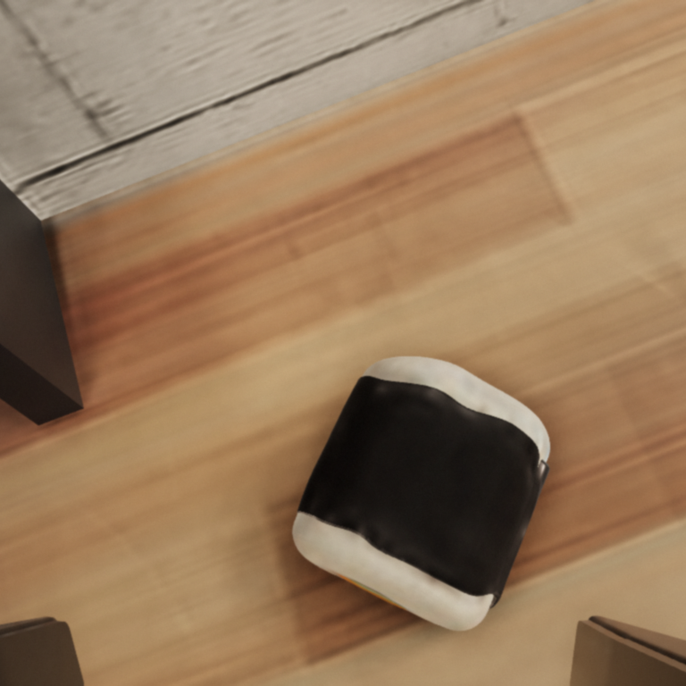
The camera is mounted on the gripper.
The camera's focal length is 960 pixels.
<question>how much do we translate the arm in the plane normal to the approach direction to target the spot at pixel (473, 382)</question>
<answer>Right: 0.8 in, up: 0.1 in.</answer>
<question>How far in front of the end effector tip, along its axis, is the spot at pixel (347, 559)?</question>
<answer>~1.2 in.</answer>
<question>How far is the spot at pixel (531, 432) from where the fingertips are?</question>
<answer>~2.1 in.</answer>
<question>If we only count the gripper's forward direction, how far is the spot at pixel (473, 382) from the fingertips?</question>
<answer>~1.9 in.</answer>
